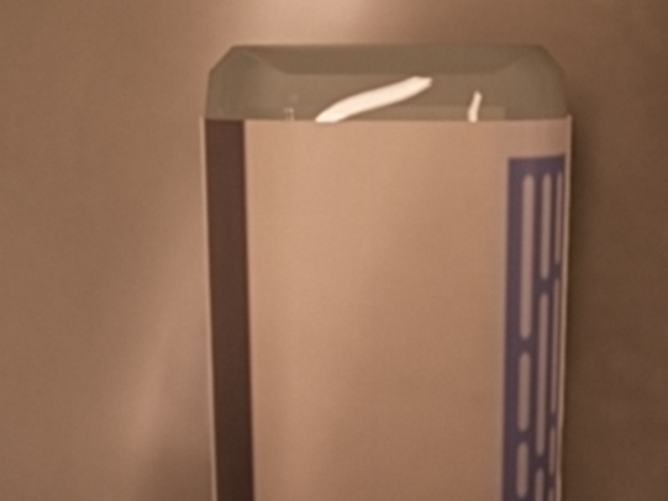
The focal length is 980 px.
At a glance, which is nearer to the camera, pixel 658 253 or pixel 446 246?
pixel 446 246

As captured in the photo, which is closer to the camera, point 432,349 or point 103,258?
point 432,349

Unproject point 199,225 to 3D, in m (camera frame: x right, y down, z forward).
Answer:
(-0.028, -0.005, 0.209)

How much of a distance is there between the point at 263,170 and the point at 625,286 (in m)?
0.091

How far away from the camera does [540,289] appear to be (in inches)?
5.73

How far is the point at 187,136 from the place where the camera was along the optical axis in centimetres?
20.6

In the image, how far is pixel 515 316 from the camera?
145 mm

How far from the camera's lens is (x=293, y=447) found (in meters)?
0.152

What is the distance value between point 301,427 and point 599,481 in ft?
0.284

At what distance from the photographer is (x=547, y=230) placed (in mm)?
145

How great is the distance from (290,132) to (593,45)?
0.259 feet

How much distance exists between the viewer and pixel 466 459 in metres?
0.148

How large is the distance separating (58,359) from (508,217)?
11.9cm

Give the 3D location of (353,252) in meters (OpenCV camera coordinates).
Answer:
(0.003, 0.000, 0.145)

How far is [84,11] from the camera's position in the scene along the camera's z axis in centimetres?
20.4

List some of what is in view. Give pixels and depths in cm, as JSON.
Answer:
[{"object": "clear plastic bottle", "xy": [410, 169], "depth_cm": 14.1}]

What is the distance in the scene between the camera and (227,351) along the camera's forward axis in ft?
0.502
